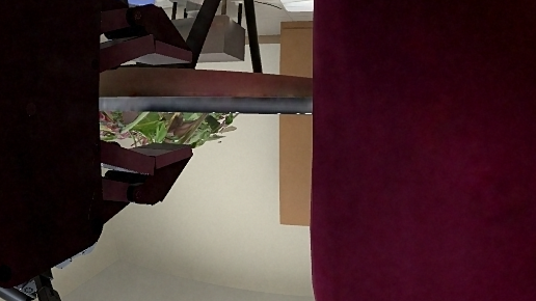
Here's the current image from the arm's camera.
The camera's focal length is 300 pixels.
(1) How far must you still advance to be level with the spot at (180, 127)? [mm] Tell me briefly.
Solution: Still 228 mm.
(2) Per the end effector's camera, does it need to go up or down to point at the spot at (180, 127)? Tell me briefly.
Solution: The answer is down.
